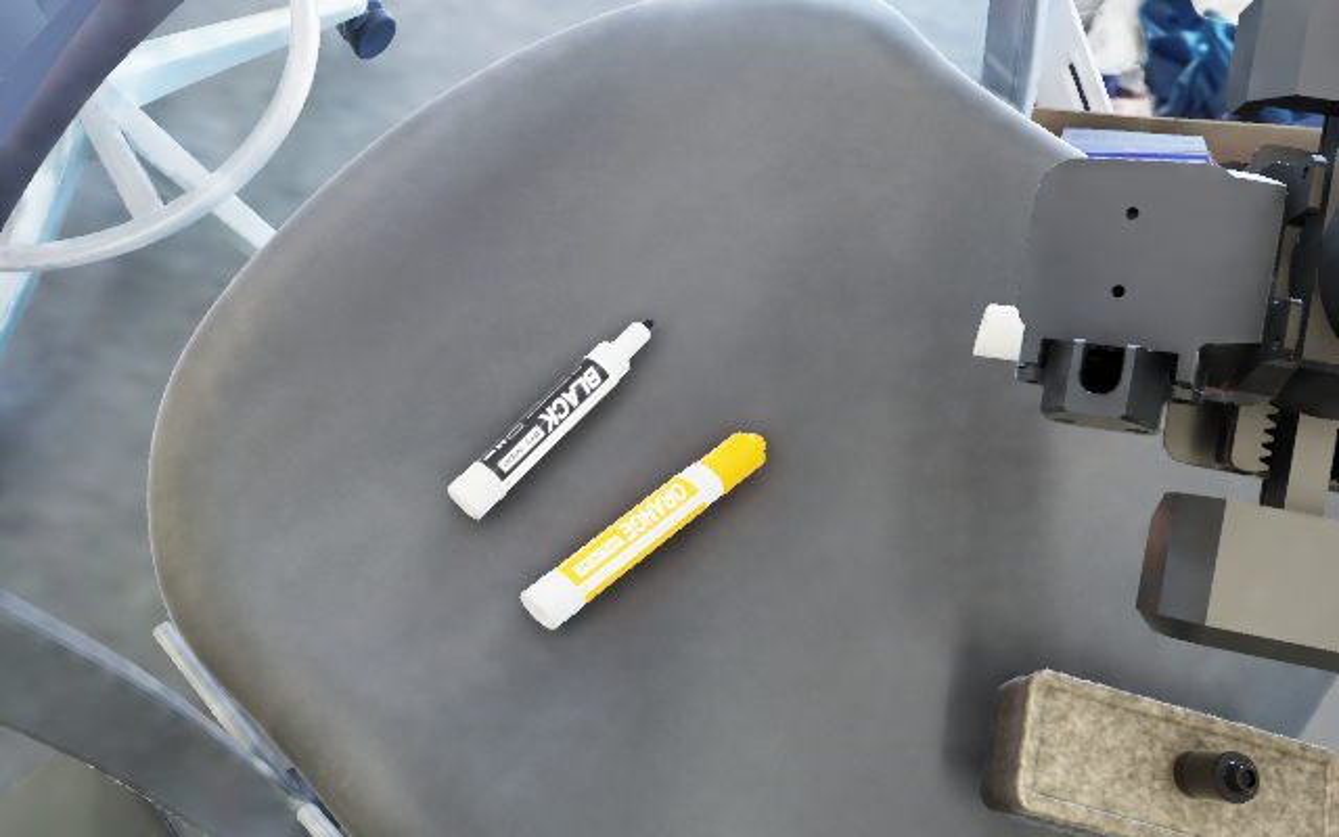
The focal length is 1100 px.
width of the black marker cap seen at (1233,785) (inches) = 0.7
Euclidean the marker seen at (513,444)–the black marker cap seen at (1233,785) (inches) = 11.7
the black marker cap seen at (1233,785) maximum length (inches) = 1.2
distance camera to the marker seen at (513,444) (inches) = 18.2
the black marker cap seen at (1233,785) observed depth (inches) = 14.9
